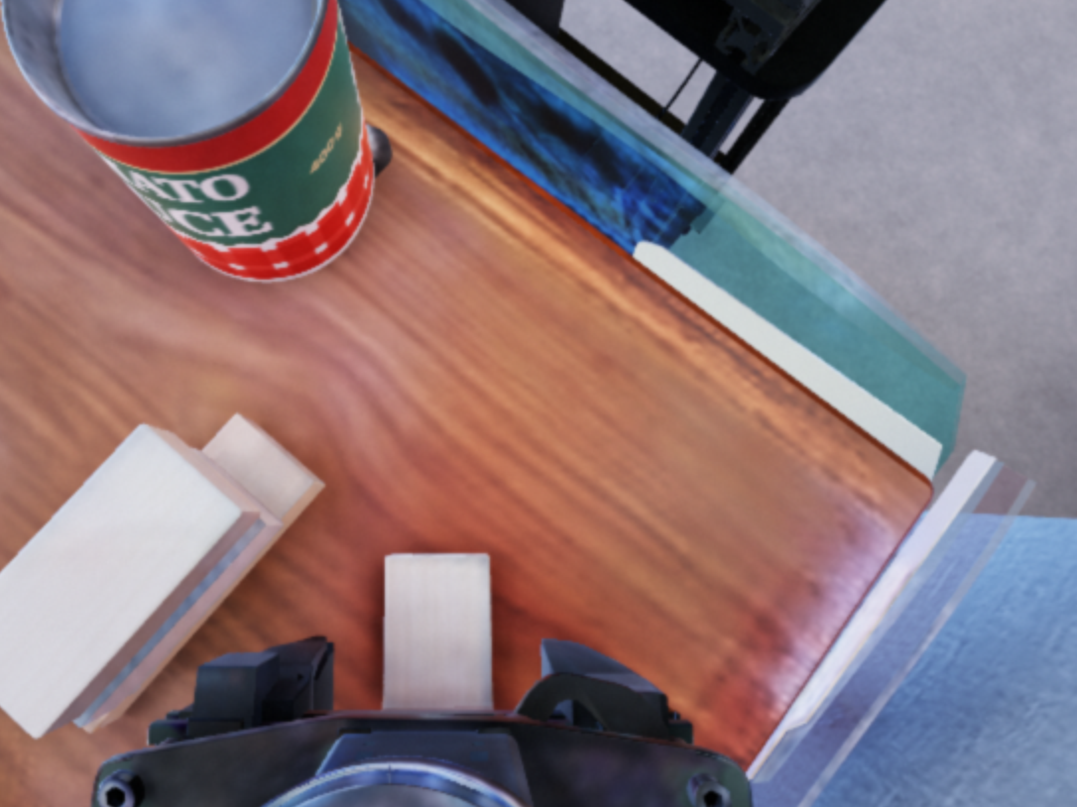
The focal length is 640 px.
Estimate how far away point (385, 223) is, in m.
0.206
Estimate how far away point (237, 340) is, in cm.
20.0
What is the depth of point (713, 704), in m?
0.187
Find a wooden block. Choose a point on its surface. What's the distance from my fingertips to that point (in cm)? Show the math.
Where the fingertips would meet: at (438, 694), depth: about 16.3 cm
Wooden block: at (427, 585), depth: about 17.8 cm
Forward = object depth - fingertip depth = 17.8 - 16.3 = 1.5 cm
Right of the fingertips: about -0.4 cm
Down from the fingertips: about -2.4 cm
Total distance = sqrt(forward^2 + right^2 + down^2) = sqrt(1.5^2 + (-0.4)^2 + (-2.4)^2) = 2.9 cm
